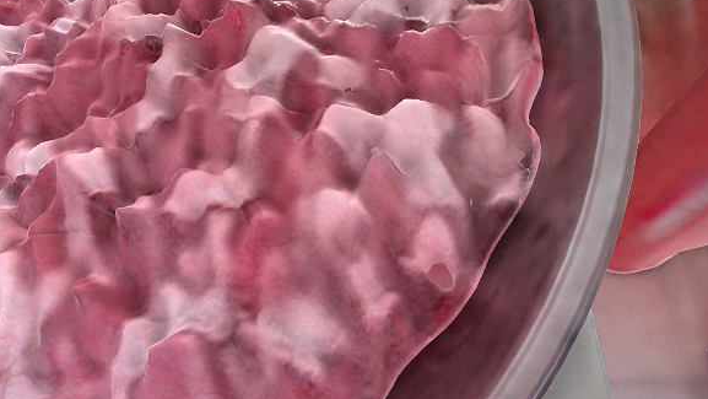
- I need to know which is nearer the camera, the point at <90, 53> or the point at <400, 241>.
- The point at <400, 241>.
- What's the distance to the point at <194, 325> from the camera position?
- Approximately 3.8 inches.
- From this vantage point, how far off is the point at <481, 309>?
- Approximately 3.5 inches.
- Estimate depth: the point at <604, 292>.
- Approximately 20.9 inches.
